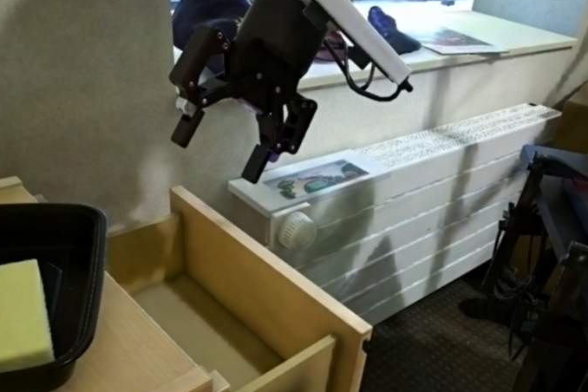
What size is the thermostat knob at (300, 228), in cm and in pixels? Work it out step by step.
True size ≈ 6.2 cm
Opposite edges: (284, 245), (310, 219)
Apparent size = √((310 - 284)² + (245 - 219)²) = 37 px
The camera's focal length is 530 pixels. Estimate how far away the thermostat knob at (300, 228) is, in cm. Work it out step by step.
Distance from the camera = focal length × true size / apparent size = 530 × 6.2 / 37 = 88.8 cm
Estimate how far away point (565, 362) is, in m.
0.740
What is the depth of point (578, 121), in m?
1.394
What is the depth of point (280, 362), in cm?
70.1
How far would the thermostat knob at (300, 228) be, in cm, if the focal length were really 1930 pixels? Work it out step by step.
Distance from the camera = focal length × true size / apparent size = 1930 × 6.2 / 37 = 323.4 cm
